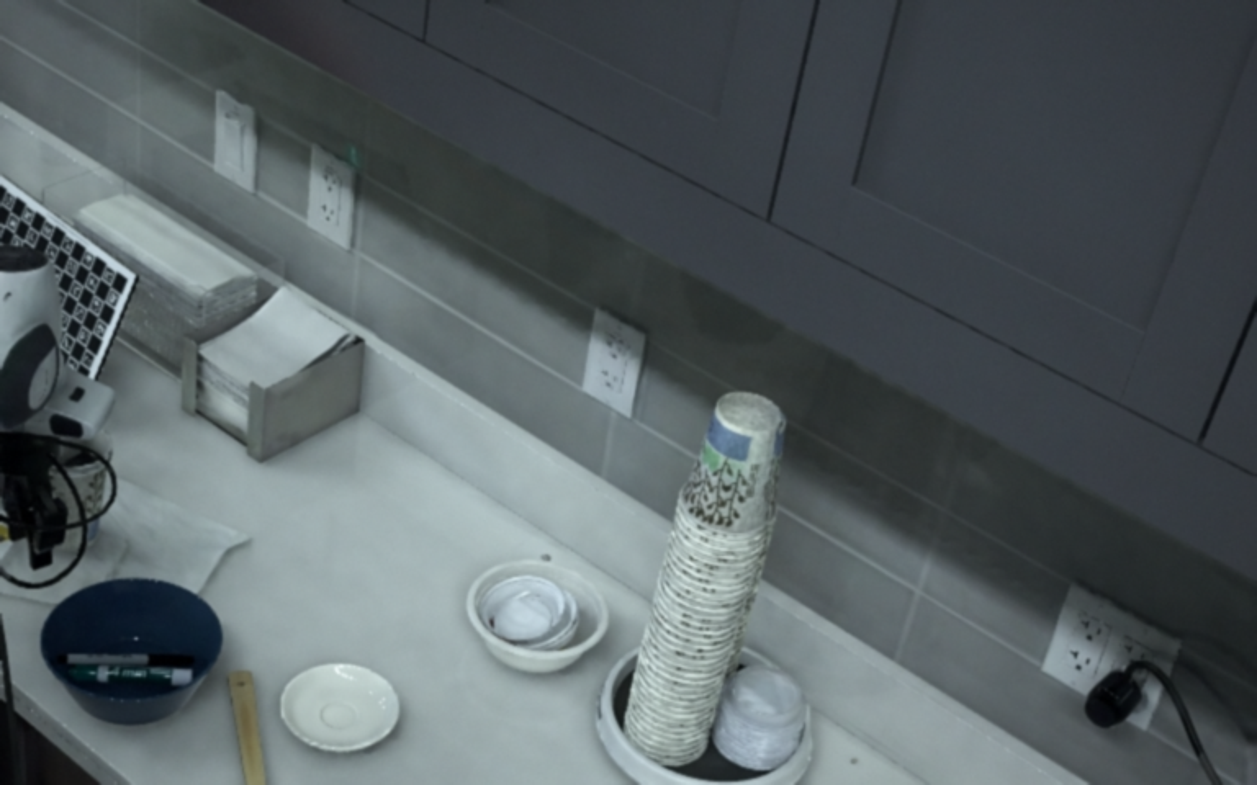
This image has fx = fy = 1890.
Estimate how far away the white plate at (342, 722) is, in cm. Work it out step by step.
Real size ≈ 12.0 cm
Edge pixels: (280, 708), (398, 708)
Apparent size = 398 - 280 = 118 px
Distance = focal length × real size / apparent size = 1890 × 12.0 / 118 = 192.2 cm
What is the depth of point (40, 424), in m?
1.79
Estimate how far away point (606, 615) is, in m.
2.04
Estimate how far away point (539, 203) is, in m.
2.05
